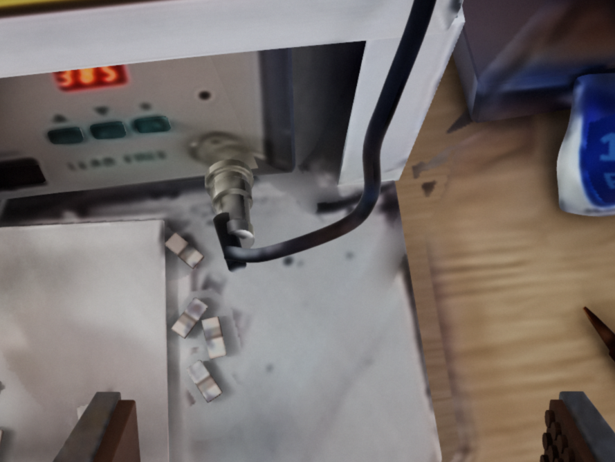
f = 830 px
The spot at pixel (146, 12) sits 0.191m from the camera.
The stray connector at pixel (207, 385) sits 0.311m from the camera.
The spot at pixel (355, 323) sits 0.322m from the camera.
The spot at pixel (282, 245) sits 0.270m from the camera.
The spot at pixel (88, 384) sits 0.310m from the camera.
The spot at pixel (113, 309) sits 0.318m from the camera.
